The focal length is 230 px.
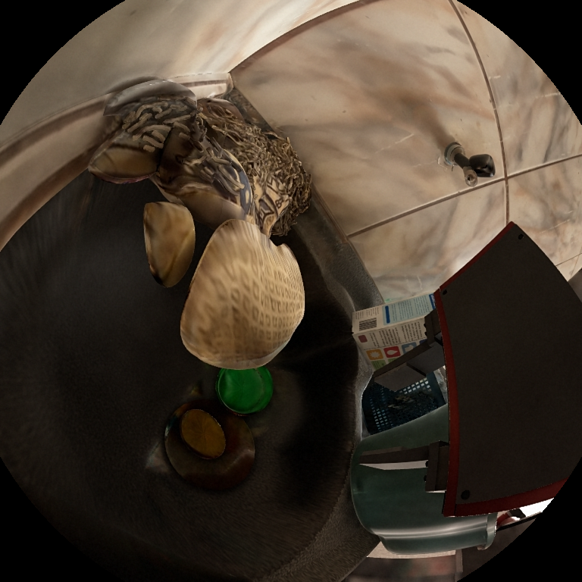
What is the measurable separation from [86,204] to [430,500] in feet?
1.381

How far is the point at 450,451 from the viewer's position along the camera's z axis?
7.0cm

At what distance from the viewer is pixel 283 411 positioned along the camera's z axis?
36.5 centimetres

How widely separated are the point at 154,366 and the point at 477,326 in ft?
1.187

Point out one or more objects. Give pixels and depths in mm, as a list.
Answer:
- green disc [242,390]: 359 mm
- black tap knob [480,163]: 194 mm
- round lid [196,433]: 257 mm

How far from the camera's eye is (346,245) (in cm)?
41.4

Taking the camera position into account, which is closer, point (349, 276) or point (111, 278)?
point (111, 278)

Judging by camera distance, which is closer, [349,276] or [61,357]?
[61,357]

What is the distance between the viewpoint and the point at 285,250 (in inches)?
8.24

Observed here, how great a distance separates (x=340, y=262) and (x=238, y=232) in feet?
1.066

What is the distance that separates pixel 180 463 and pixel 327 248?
0.409m

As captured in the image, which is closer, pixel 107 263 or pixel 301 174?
pixel 107 263

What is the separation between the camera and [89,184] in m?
0.087

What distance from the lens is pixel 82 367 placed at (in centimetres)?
17.4

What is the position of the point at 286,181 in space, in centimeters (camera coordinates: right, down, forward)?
(-0.5, -14.1, 27.4)

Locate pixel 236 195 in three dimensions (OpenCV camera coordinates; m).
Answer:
(-0.034, -0.060, 0.133)

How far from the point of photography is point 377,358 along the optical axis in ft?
1.334

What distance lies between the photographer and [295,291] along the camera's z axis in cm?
20.4
